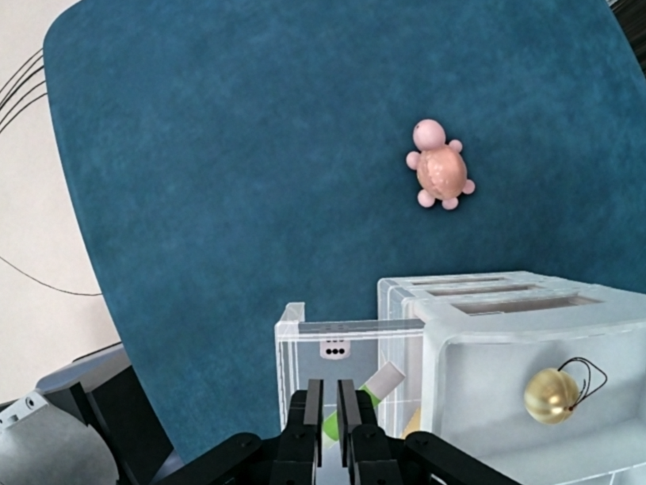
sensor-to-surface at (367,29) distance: 373 mm
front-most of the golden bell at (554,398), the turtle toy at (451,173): the golden bell
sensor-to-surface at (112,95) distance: 376 mm
